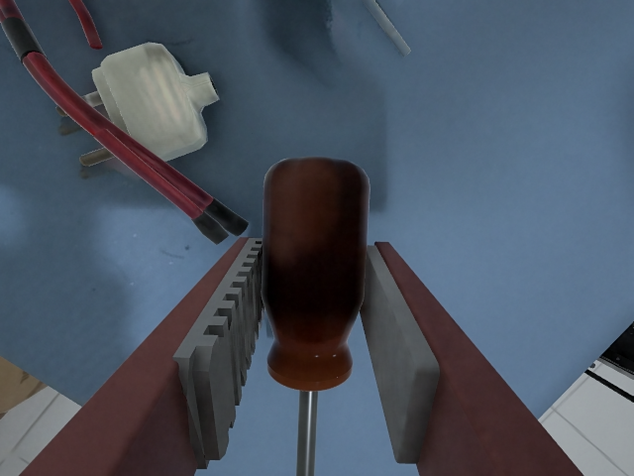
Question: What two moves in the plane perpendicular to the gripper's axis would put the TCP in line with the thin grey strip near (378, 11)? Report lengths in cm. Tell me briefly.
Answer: Shift 2.5cm right and 7.9cm up.

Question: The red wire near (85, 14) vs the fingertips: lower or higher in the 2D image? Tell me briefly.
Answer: The red wire near (85, 14) is higher in the 2D image.

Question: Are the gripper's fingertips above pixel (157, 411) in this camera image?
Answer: Yes.

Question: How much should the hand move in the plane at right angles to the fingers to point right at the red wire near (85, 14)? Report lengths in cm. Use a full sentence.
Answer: For a straight-on approach to the red wire near (85, 14), shift the end effector 8.5cm left and 7.7cm up.

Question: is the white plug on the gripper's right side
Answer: No

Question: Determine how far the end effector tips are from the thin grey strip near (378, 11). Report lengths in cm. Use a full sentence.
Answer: The separation between the fingertips and the thin grey strip near (378, 11) measures 10.5cm.

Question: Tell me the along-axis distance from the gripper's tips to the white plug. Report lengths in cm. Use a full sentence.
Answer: Looking down the gripper's axis, the fingertips are behind the white plug by 3.9cm.

